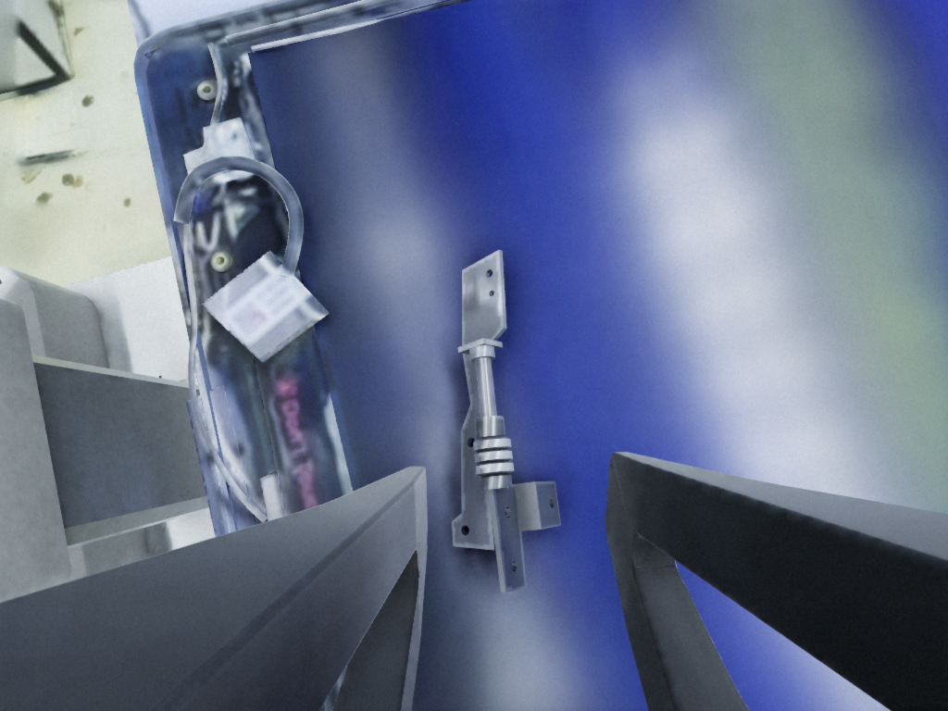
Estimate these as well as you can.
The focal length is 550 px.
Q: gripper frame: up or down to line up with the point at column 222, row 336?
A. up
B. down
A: A
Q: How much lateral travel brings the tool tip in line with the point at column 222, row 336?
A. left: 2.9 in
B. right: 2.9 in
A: A
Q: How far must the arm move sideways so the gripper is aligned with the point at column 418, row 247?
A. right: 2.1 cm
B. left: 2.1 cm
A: B
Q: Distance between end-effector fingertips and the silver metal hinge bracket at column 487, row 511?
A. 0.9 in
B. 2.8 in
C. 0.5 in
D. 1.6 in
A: D
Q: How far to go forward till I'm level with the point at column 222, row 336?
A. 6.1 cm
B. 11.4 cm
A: A
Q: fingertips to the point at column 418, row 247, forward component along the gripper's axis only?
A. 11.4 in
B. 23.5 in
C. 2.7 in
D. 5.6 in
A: C
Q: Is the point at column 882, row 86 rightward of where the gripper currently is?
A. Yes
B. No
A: A
